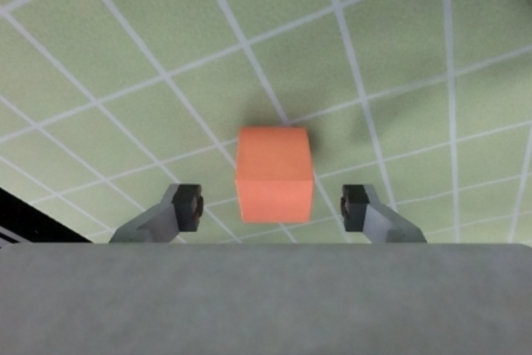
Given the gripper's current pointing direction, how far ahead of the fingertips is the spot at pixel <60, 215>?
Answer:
about 4cm
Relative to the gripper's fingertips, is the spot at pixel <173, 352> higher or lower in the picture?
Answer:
lower
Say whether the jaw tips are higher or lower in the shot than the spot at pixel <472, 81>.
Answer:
lower
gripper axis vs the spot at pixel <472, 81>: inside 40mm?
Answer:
no
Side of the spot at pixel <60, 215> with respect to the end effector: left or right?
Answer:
left
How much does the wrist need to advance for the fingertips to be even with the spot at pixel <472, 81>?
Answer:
about 1cm
